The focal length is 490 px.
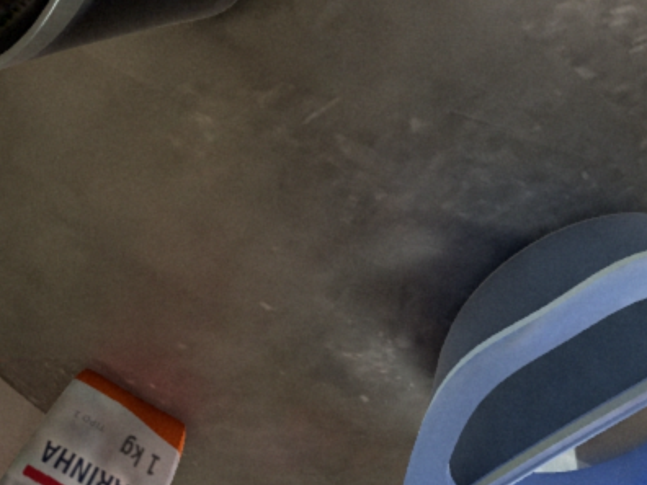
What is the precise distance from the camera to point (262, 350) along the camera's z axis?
344 millimetres

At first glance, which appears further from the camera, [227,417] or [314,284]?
[227,417]

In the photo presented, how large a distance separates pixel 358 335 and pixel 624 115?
22.0cm

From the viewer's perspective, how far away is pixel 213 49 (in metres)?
0.26

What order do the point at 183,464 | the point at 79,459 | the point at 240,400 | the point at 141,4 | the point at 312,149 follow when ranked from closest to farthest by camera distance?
the point at 141,4
the point at 312,149
the point at 79,459
the point at 240,400
the point at 183,464

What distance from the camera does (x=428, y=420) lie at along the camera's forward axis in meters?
0.13

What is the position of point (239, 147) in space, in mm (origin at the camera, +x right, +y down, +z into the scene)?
(-50, -54, 280)

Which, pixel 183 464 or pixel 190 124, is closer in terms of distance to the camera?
pixel 190 124

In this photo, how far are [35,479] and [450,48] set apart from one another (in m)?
0.39

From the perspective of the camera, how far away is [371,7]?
235 mm

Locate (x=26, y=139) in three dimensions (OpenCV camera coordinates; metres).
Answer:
(-0.214, -0.063, 0.302)

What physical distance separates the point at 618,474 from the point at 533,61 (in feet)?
1.10

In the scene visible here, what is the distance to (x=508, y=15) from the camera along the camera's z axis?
0.739ft

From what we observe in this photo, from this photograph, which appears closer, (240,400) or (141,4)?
(141,4)

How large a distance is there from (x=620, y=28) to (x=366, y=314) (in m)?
0.23

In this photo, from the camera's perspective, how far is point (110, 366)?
0.38 metres

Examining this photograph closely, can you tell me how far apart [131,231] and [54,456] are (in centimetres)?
17.6

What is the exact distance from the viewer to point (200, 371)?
0.36 meters

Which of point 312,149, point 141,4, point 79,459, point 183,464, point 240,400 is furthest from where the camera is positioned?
point 183,464

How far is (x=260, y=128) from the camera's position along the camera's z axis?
0.897ft

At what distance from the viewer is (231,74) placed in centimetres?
26.2

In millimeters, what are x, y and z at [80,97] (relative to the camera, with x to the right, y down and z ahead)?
(-160, -86, 282)

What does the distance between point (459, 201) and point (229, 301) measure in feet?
0.54
